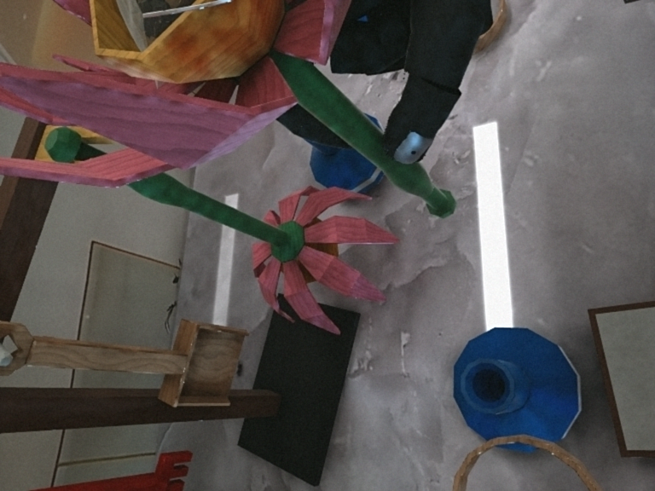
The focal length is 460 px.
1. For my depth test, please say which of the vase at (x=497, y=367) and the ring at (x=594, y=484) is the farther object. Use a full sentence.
Between the vase at (x=497, y=367) and the ring at (x=594, y=484), the more distant from the lens is the vase.
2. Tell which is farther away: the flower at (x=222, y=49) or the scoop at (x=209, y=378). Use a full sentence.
Comparing the flower at (x=222, y=49) with the scoop at (x=209, y=378), the object at greater depth is the scoop.
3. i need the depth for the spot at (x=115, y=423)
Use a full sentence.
The spot at (x=115, y=423) sits 31.5 centimetres from the camera.
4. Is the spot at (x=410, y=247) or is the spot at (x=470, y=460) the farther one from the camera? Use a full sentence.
Between the spot at (x=410, y=247) and the spot at (x=470, y=460), the more distant from the lens is the spot at (x=410, y=247).
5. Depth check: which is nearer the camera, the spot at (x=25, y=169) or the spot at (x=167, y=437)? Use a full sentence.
Of the spot at (x=25, y=169) and the spot at (x=167, y=437), the camera is closer to the spot at (x=25, y=169).
